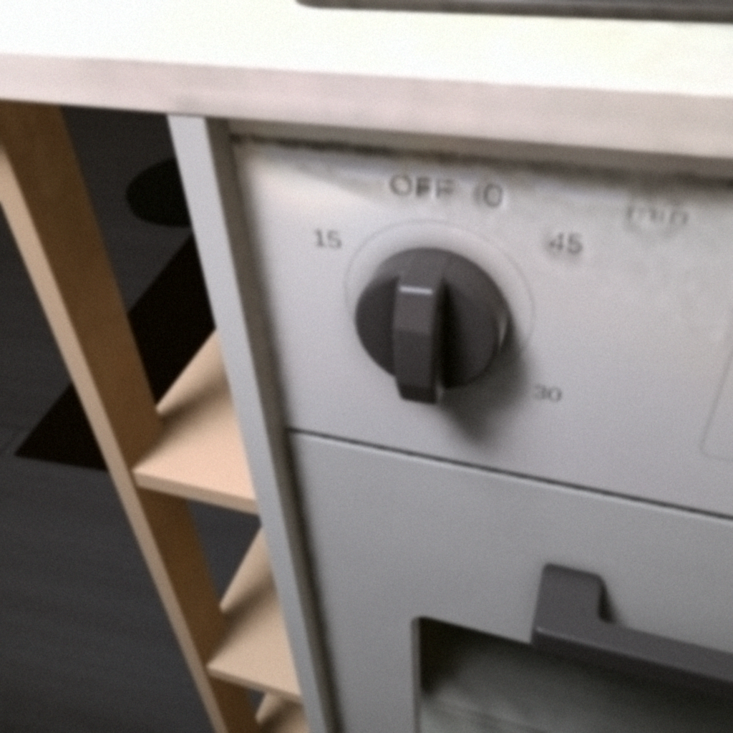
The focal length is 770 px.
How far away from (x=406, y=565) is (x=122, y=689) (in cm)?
46.4

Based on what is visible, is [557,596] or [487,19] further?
[557,596]

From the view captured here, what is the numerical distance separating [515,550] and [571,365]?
3.43 inches

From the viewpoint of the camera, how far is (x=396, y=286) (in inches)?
7.37

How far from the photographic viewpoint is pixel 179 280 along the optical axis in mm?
1116

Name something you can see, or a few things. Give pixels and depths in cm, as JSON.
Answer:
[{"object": "oven knob", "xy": [430, 319], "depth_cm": 18.6}]

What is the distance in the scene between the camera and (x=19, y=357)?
1009 mm

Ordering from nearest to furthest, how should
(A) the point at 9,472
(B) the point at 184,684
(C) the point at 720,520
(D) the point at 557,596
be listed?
(C) the point at 720,520
(D) the point at 557,596
(B) the point at 184,684
(A) the point at 9,472

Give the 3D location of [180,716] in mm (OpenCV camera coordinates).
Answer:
(-153, 288, 630)

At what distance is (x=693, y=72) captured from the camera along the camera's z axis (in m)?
0.15

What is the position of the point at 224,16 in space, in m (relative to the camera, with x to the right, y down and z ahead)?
(-0.037, -0.092, 0.200)

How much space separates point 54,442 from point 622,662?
77.0 cm

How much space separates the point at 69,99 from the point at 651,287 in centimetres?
15.2

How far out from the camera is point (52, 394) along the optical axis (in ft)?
3.11

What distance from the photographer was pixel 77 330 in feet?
0.94

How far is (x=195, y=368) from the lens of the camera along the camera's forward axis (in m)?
0.39

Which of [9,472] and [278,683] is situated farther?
[9,472]

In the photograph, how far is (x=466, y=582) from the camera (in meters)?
0.29
